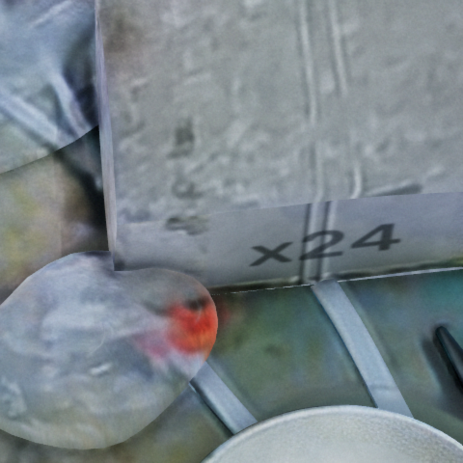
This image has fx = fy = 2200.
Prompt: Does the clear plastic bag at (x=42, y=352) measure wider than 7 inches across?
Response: No

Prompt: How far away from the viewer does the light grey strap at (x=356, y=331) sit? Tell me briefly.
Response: Approximately 29.1 inches.

